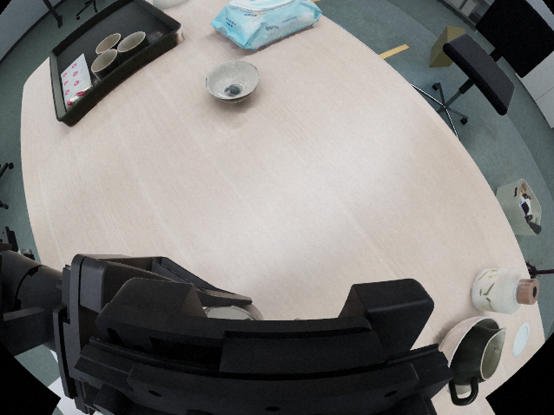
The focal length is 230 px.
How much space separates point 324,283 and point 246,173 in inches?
6.29

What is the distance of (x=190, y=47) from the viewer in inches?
12.73

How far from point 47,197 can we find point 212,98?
1.094 ft

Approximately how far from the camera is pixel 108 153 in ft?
0.91

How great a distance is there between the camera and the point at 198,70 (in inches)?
12.23

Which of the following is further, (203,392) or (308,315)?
(308,315)

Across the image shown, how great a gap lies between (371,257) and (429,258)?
9.3 cm

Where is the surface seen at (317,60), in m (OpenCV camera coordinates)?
(0.066, -0.240, 0.323)

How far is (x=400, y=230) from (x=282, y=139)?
0.19m

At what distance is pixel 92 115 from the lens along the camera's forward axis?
0.955 feet

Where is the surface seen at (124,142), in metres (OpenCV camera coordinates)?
(-0.224, -0.095, 0.281)

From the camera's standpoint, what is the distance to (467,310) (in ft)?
0.81

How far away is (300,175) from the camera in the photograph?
0.28 m

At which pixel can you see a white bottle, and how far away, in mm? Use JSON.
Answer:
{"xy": [493, 284], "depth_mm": 211}

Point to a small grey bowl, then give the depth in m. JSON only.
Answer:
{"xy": [241, 77], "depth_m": 0.291}

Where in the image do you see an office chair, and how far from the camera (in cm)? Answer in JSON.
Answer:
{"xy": [490, 80], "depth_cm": 66.3}

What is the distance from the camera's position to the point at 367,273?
0.844ft

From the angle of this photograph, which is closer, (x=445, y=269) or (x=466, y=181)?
(x=445, y=269)

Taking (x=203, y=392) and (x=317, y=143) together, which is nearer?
(x=203, y=392)

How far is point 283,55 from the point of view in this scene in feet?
1.05
